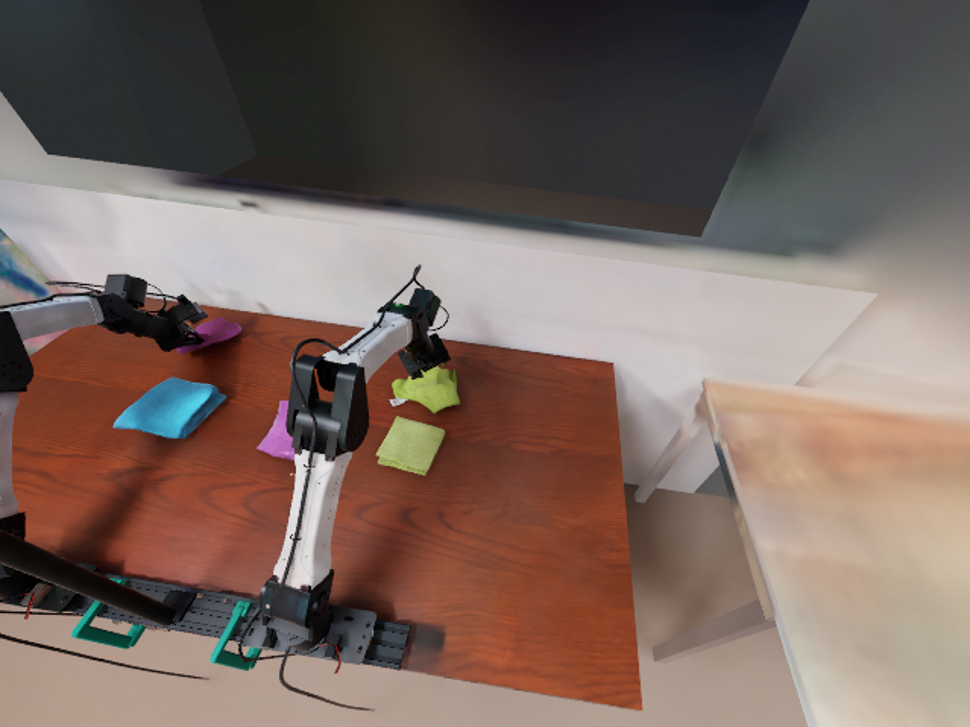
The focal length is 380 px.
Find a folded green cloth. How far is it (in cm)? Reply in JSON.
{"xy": [401, 440], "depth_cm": 89.5}
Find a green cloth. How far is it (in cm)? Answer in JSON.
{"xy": [436, 392], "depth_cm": 94.6}
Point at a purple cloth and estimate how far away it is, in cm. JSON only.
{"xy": [213, 328], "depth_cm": 111.3}
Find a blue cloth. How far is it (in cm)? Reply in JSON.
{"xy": [173, 407], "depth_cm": 87.3}
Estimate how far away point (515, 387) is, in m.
1.06
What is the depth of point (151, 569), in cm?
69.5
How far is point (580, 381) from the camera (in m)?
1.10
